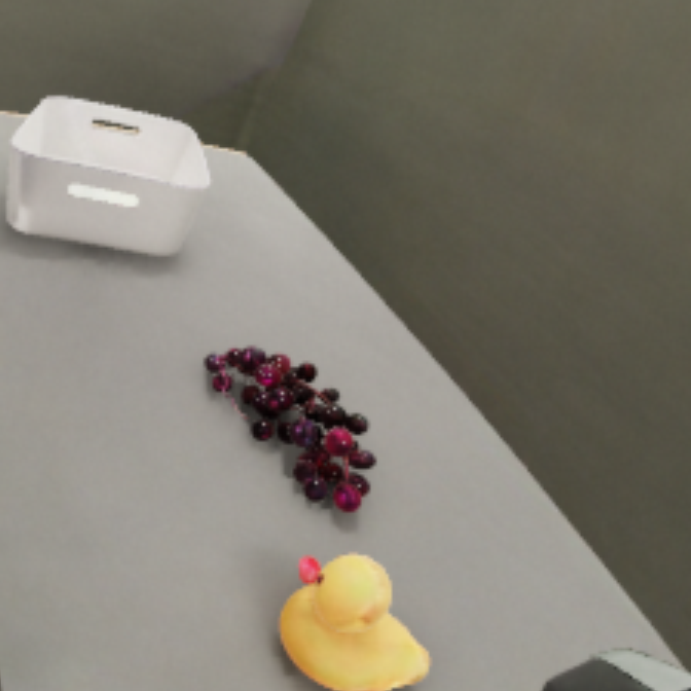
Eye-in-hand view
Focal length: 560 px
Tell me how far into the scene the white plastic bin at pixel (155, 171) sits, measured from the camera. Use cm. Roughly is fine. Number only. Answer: 76
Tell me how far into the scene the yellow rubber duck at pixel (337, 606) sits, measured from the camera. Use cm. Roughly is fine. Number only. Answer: 24
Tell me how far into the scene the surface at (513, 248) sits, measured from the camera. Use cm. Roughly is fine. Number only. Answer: 75
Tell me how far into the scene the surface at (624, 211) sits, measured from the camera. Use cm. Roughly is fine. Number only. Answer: 62
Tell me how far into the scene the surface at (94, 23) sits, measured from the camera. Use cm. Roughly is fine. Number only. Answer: 106
